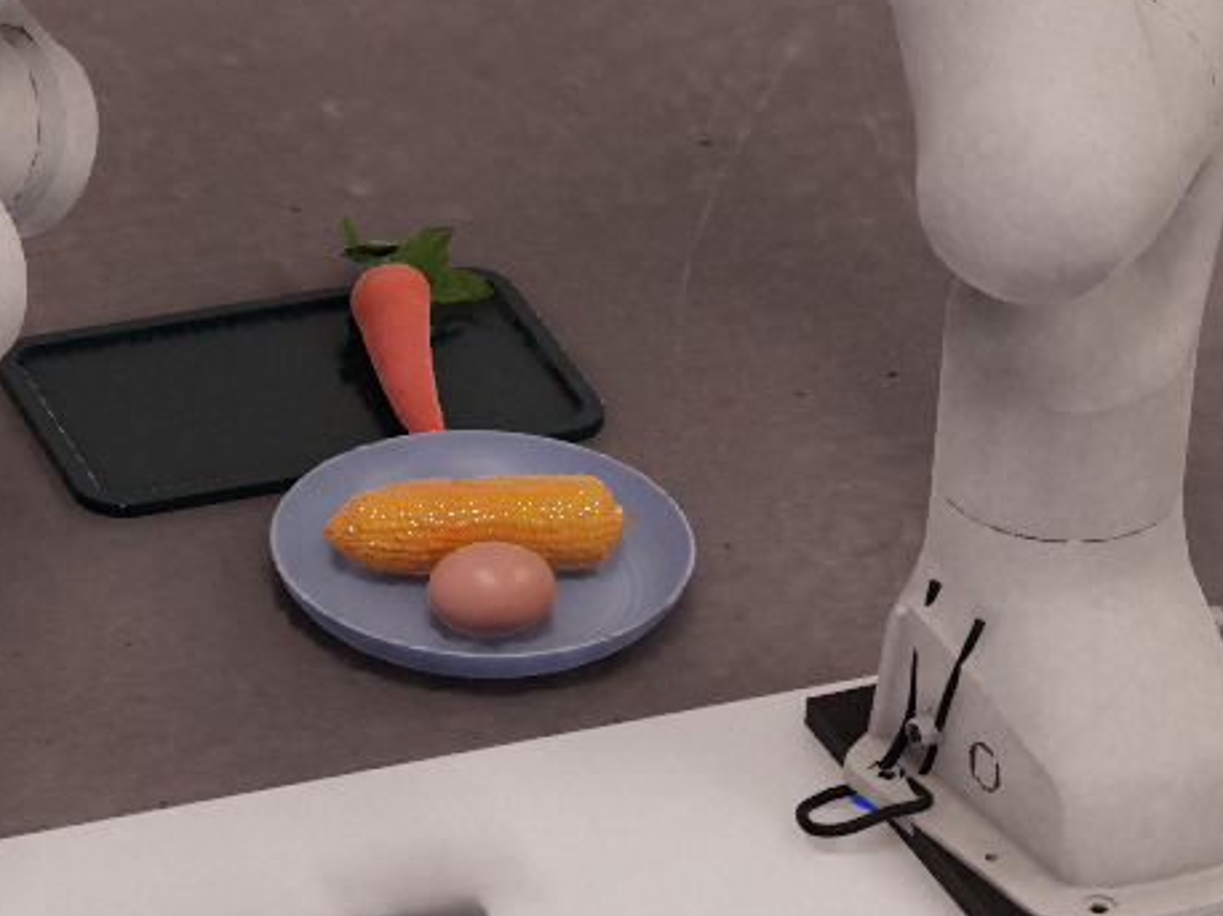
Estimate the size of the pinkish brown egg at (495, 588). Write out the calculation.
Real size ≈ 5.9 cm
Endpoints: (427, 588), (555, 588)
Apparent size = 555 − 427 = 128 px
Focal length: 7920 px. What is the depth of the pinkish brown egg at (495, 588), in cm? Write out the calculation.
Depth = focal length × real size / apparent size = 7920 × 5.9 / 128 = 365.1 cm
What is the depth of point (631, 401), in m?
3.84
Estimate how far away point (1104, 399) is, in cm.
341.7
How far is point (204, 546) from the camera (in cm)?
371.7
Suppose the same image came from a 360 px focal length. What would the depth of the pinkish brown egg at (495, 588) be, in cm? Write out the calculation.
Depth = focal length × real size / apparent size = 360 × 5.9 / 128 = 16.6 cm
